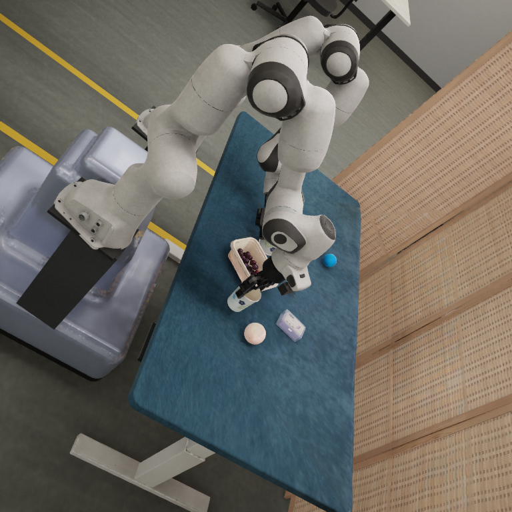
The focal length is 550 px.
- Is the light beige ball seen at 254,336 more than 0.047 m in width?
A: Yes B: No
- A: Yes
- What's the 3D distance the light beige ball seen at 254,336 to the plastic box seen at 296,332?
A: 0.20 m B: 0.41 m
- A: 0.20 m
